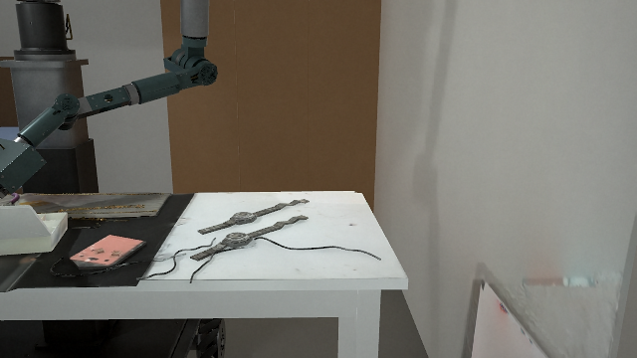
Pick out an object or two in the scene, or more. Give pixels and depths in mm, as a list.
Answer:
- pink earring card (119, 250): 838 mm
- steel wristwatch (236, 241): 876 mm
- white compartment box (31, 239): 826 mm
- grey cloth (94, 201): 1089 mm
- black mat (157, 231): 935 mm

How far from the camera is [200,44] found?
1.26 metres

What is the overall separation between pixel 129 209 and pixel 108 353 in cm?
54.6

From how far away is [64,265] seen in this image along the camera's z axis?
31.28 inches

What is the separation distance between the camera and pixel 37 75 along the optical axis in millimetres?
1226

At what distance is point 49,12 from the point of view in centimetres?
121.6

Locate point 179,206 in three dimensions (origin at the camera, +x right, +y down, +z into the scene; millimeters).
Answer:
(-284, 56, 1073)

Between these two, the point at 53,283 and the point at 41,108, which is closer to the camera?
the point at 53,283

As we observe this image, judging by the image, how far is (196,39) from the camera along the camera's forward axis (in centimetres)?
130.3

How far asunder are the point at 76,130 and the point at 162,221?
1.596 ft

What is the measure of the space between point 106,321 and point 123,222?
644mm

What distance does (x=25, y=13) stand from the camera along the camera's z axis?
120.1 centimetres

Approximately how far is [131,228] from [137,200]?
0.16 metres

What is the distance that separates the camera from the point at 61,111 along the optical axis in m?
1.04

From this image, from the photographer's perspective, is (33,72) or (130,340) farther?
(130,340)

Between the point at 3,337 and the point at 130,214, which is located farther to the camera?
the point at 3,337

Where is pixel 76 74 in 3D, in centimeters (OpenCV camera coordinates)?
(-60.2, -26.1, 130.3)

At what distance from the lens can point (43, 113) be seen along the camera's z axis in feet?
3.33
